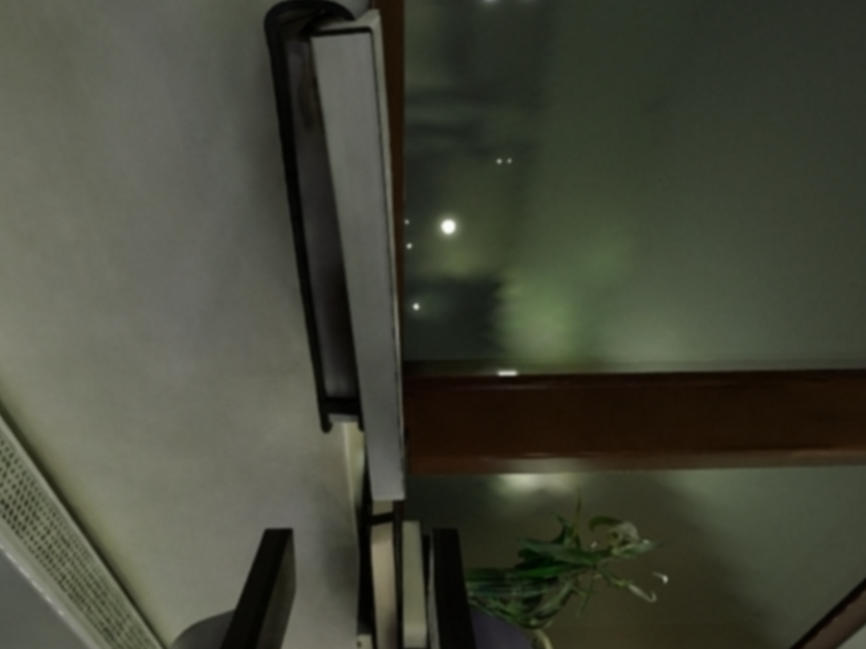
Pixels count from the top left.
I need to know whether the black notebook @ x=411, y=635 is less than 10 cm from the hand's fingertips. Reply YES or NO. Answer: NO.
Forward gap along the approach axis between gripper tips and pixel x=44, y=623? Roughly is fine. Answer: Around 13 cm.
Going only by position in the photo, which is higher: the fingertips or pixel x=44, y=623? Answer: The fingertips.
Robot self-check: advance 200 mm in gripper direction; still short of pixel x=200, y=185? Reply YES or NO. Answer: NO.
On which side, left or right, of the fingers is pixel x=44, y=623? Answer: Left.
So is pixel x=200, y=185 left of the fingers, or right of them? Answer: Left.
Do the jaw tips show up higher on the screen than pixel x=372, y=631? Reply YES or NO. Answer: YES.
